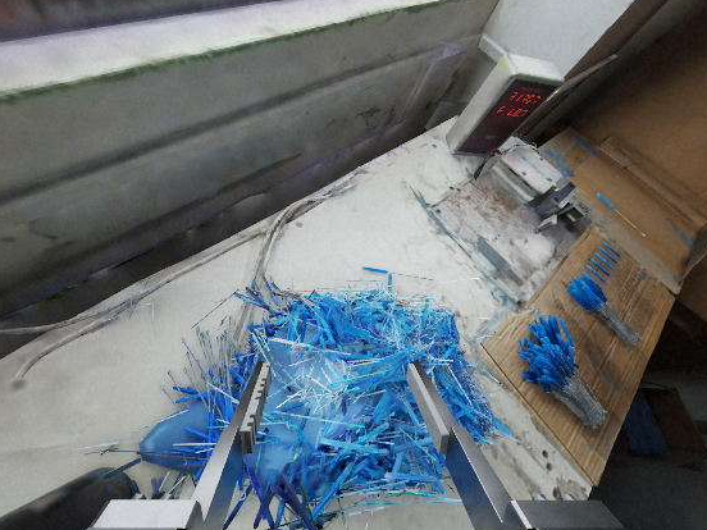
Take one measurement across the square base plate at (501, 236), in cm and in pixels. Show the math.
Real size ≈ 23.4 cm
Opposite edges: (473, 178), (558, 262)
Apparent size = √((558 − 473)² + (262 − 178)²) = 120 px
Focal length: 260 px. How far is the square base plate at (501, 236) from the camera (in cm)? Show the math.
Distance from the camera = focal length × real size ÷ apparent size = 260 × 23.4 ÷ 120 = 50.7 cm
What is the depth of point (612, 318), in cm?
46.0
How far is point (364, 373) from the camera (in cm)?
24.4
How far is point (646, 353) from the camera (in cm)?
46.6
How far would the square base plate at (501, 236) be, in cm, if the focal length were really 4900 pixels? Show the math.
Distance from the camera = focal length × real size ÷ apparent size = 4900 × 23.4 ÷ 120 = 955.5 cm
